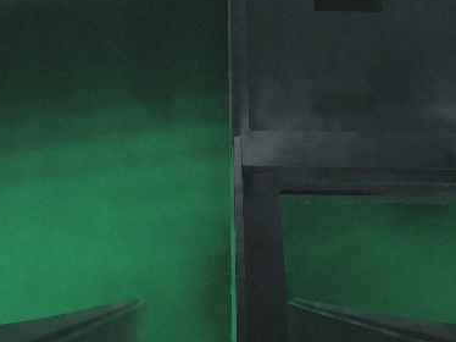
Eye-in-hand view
What about the spot at (174, 22), within 40 millimeters of the jaw tips? Nope.
What about the spot at (29, 274), within 20 millimeters of the jaw tips? Nope.
